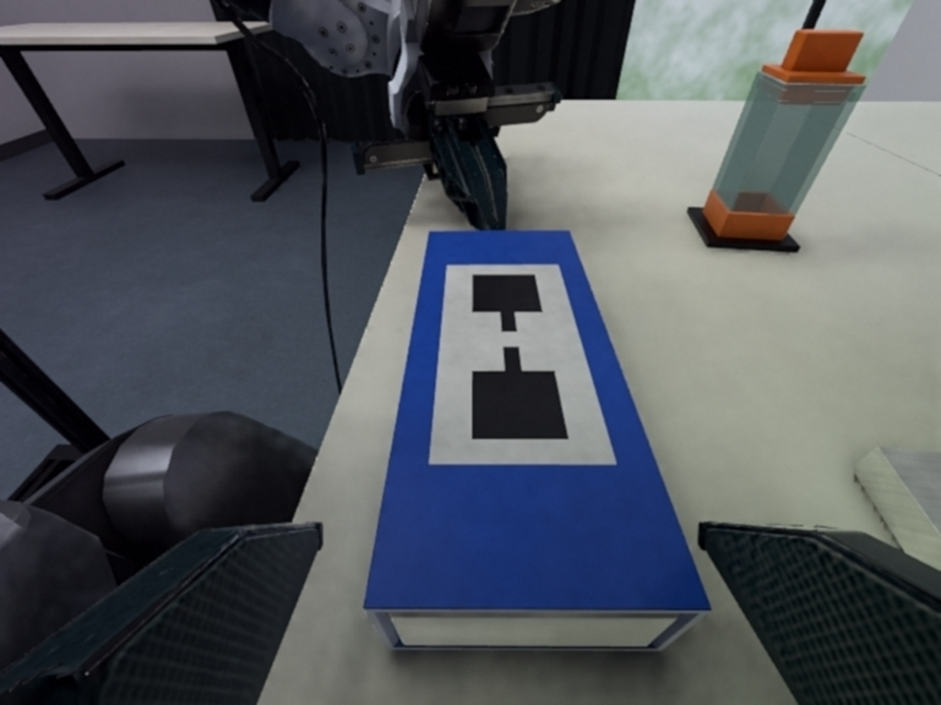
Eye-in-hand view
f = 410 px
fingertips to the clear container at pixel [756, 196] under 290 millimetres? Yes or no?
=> yes
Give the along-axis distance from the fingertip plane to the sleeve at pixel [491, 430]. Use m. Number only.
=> 0.016
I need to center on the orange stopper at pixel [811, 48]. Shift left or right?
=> right
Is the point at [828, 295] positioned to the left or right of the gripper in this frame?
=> right
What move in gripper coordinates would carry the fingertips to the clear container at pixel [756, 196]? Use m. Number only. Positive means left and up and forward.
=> [-0.142, +0.115, +0.134]
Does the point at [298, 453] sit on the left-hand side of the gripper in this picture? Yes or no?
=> yes
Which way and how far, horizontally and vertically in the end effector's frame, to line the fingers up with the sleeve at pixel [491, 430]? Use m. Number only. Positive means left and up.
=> [+0.003, +0.019]
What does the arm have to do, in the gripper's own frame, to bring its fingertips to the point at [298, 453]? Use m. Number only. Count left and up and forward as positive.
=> [+0.131, -0.043, +0.202]
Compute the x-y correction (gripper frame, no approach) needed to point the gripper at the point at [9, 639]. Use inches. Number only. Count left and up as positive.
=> [+7.0, -2.7]
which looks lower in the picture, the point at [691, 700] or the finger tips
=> the point at [691, 700]
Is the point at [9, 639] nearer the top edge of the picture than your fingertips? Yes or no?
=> no
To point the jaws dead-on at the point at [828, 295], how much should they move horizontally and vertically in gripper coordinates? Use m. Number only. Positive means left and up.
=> [-0.164, +0.061]
